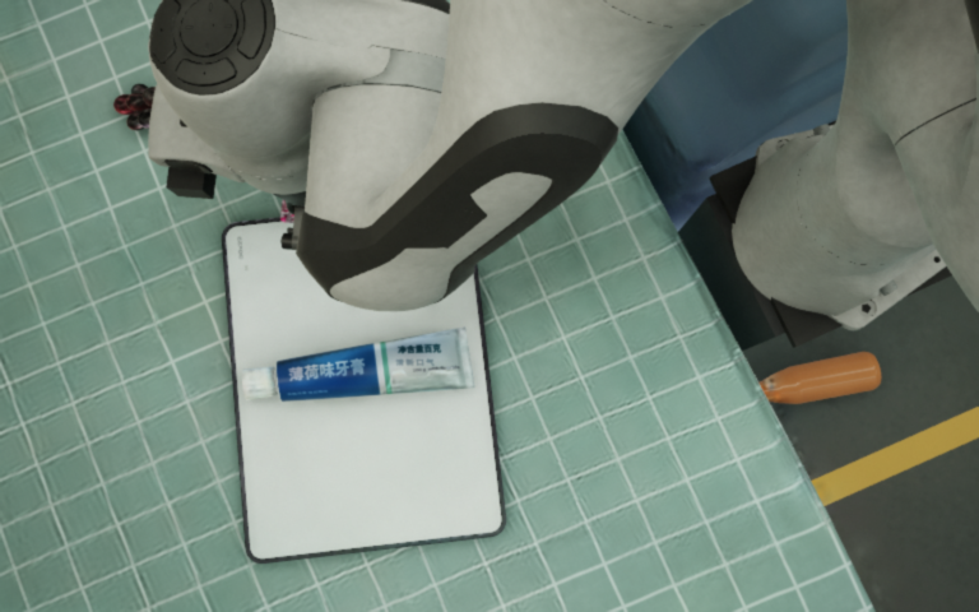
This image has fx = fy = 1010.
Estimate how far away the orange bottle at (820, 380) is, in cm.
151.5
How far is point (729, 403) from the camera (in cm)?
89.3
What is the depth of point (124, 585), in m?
0.872
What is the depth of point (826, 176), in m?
0.705
